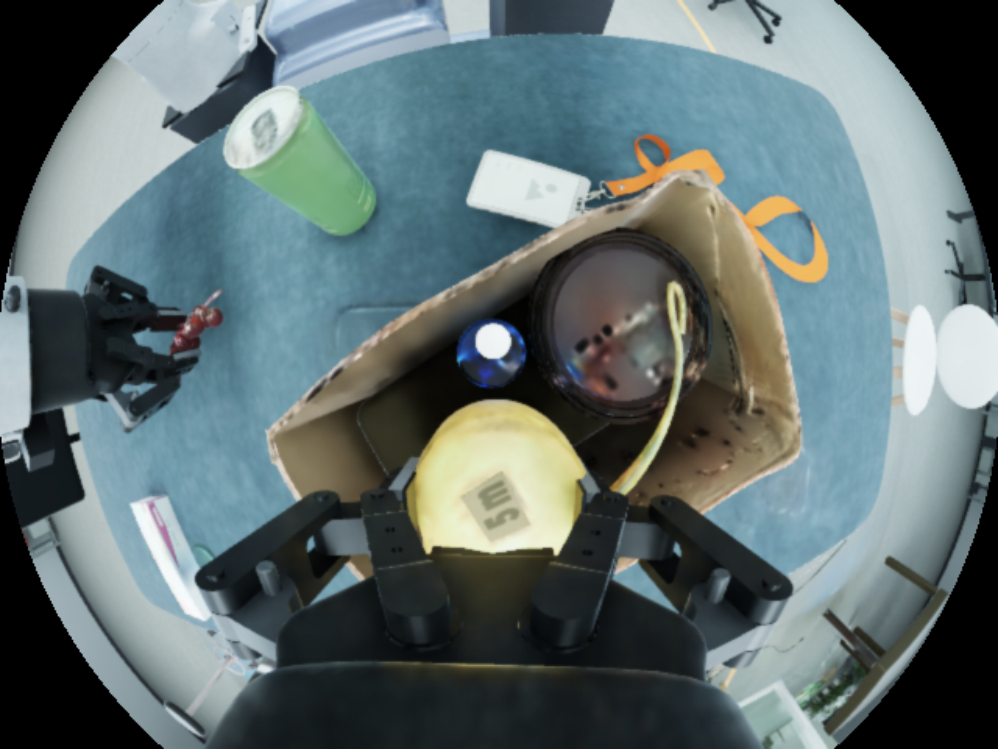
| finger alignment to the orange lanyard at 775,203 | Right 30.3 centimetres, up 21.8 centimetres |
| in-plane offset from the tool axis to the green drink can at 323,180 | Left 11.0 centimetres, up 16.5 centimetres |
